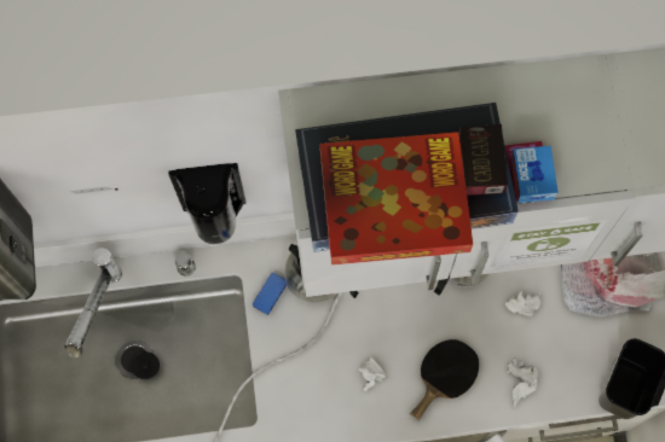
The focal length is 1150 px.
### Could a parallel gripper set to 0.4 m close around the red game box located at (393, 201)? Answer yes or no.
yes

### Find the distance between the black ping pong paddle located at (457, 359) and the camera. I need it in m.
3.2 m

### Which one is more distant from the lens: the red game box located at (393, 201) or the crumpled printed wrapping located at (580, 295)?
the crumpled printed wrapping

